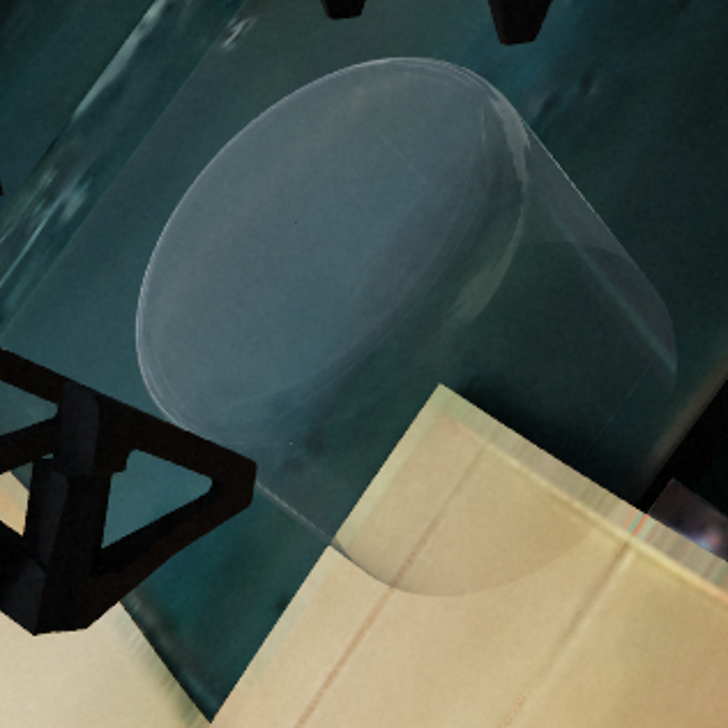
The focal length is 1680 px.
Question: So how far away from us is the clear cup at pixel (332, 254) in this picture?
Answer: Approximately 0.550 m

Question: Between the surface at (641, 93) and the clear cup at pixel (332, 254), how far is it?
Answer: Approximately 0.203 m

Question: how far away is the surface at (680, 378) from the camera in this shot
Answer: Approximately 0.621 m

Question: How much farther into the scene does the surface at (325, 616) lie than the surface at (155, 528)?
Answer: Approximately 0.159 m

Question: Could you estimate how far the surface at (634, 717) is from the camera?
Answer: Approximately 0.557 m

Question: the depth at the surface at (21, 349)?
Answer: Approximately 0.857 m

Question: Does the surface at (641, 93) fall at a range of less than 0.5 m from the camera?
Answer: No

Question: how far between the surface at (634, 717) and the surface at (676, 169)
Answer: Approximately 0.223 m

